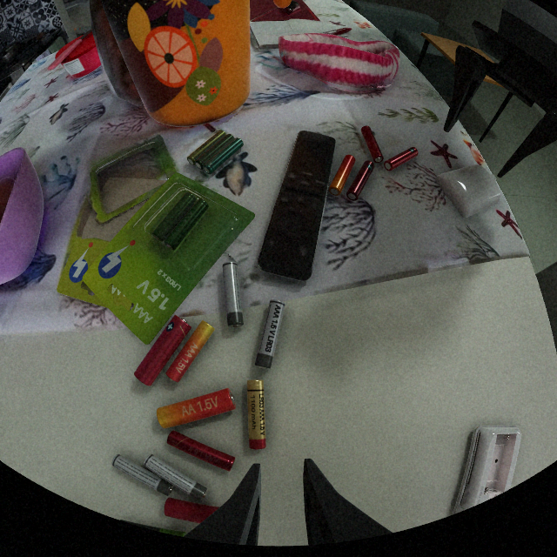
Q: Say the depth of the surface at 152,533. (in millimeters)
A: 12 mm
Q: Tell me which of the thin red battery at 194,446 and the black remote at 293,258 is more distant from the lens.
A: The black remote
Q: How far away does the pink striped headband at 342,70 sit from the point where this was shot (millimeters)?
A: 256 mm
